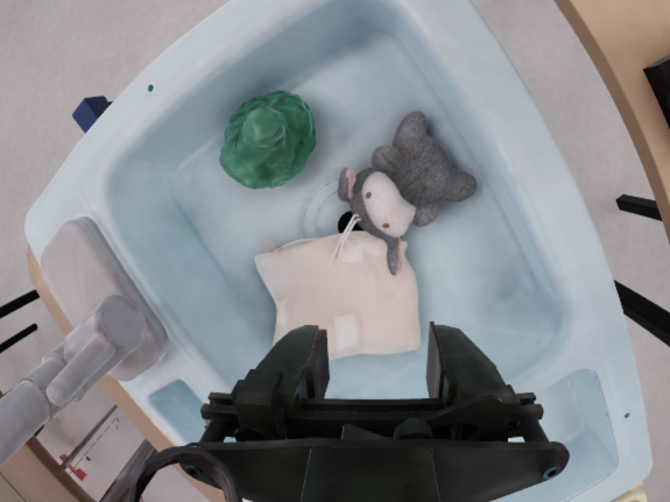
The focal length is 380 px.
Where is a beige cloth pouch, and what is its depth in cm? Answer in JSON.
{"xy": [355, 296], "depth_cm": 20.3}
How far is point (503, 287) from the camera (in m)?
0.22
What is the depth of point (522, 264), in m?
0.22
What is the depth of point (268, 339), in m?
0.23
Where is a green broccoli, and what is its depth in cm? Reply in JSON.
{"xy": [282, 143], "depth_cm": 16.4}
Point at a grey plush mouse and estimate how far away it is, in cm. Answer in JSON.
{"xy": [372, 195], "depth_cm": 17.8}
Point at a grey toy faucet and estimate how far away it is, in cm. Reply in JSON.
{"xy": [35, 401], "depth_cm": 10.1}
